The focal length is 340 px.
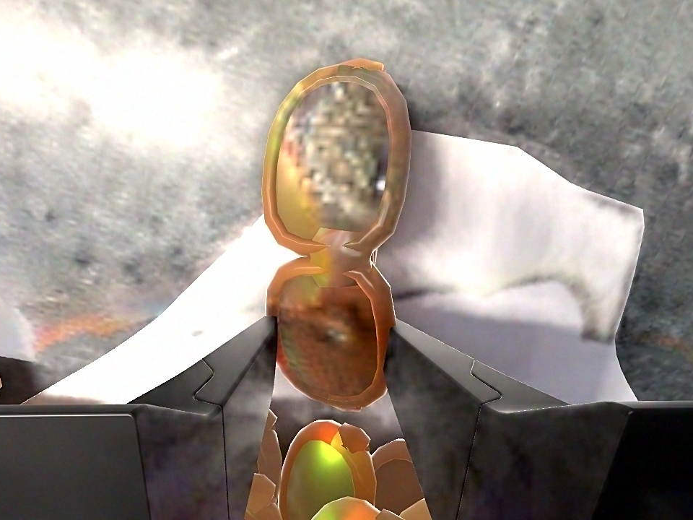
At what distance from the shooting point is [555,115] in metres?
0.115

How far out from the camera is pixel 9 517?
0.101 feet

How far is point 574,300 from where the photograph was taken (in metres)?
0.133

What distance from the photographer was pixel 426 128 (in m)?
0.111

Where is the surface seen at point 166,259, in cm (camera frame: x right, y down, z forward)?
(-6.2, 0.0, 11.4)

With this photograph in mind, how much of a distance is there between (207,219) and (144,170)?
24 mm

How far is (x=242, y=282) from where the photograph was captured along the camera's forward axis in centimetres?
11.7

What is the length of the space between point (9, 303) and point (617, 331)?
0.733 ft

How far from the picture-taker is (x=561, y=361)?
5.53 inches

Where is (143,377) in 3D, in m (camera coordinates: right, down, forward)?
(-0.076, 0.044, 0.123)

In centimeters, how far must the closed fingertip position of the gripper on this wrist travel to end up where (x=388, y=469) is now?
6.8

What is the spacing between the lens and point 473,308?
130 millimetres

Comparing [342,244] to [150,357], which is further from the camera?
[150,357]

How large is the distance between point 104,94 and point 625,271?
184 millimetres

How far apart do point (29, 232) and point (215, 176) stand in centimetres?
6.4

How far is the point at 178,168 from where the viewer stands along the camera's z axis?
4.18 inches

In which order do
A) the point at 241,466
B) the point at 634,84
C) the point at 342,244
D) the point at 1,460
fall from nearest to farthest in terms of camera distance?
the point at 1,460 < the point at 241,466 < the point at 342,244 < the point at 634,84

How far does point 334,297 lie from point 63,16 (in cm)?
10.9

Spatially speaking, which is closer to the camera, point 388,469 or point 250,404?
point 250,404

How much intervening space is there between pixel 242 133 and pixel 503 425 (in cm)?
10.0

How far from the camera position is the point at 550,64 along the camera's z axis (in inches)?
4.34

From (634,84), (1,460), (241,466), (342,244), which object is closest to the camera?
(1,460)

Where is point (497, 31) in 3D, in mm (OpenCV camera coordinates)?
(45, -68, 106)

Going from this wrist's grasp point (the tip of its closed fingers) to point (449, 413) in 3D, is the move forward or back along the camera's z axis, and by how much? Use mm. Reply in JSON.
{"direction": "back", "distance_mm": 40}

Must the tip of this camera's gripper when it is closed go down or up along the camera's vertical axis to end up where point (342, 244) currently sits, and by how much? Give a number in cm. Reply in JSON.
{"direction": "up", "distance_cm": 2.7}

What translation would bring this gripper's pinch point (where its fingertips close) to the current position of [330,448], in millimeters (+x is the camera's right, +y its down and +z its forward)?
(1, 44, 16)

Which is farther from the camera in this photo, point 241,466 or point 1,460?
point 241,466
